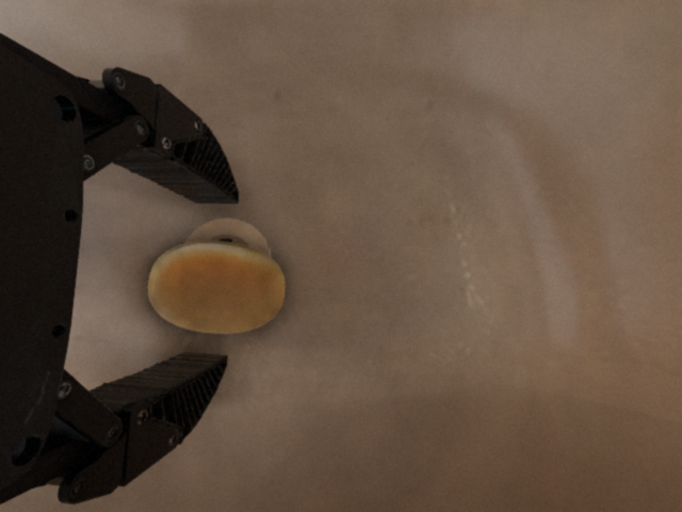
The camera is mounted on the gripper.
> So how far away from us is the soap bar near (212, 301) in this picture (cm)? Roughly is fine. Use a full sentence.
The camera is separated from the soap bar near (212, 301) by 18 centimetres.
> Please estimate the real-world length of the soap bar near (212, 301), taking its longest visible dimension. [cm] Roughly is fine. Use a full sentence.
A ruler laid along the soap bar near (212, 301) would read about 8 centimetres.
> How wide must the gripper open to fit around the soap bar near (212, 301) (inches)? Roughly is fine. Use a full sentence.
The width across the soap bar near (212, 301) works out to 2 inches.
